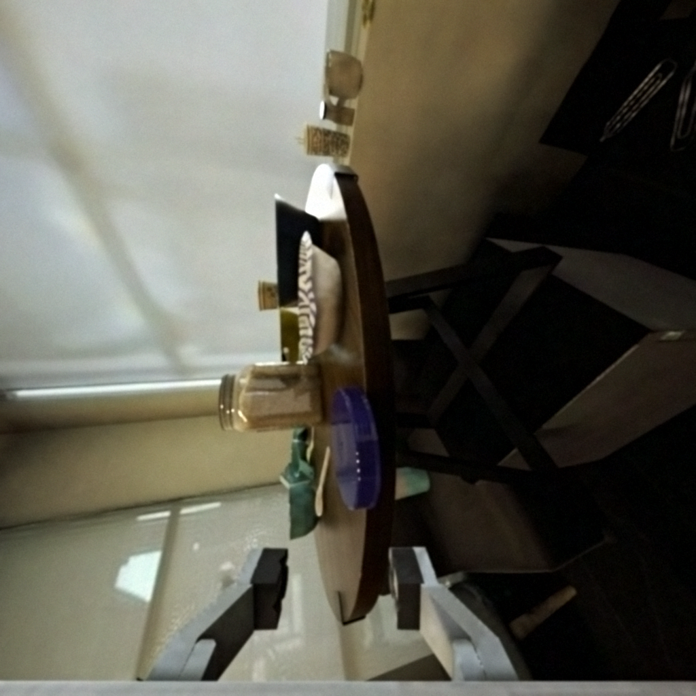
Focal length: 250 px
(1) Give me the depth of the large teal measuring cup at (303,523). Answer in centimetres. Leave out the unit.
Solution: 45.4
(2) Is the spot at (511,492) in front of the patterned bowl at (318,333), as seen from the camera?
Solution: no
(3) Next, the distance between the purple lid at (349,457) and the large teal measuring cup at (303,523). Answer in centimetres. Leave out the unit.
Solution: 37.2
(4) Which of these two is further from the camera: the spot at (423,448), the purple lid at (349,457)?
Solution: spot at (423,448)
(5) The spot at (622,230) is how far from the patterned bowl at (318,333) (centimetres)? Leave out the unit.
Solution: 119.9
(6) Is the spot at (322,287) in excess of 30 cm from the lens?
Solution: no
